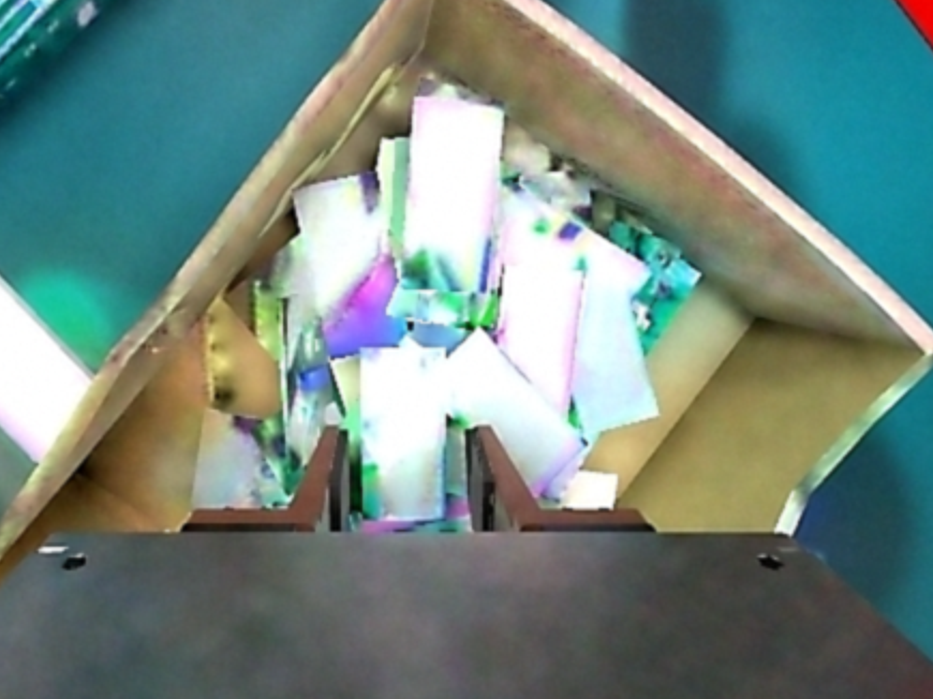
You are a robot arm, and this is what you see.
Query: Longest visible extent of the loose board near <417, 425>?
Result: 57 millimetres
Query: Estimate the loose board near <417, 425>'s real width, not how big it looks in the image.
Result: 27 millimetres
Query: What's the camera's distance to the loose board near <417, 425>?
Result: 213 millimetres
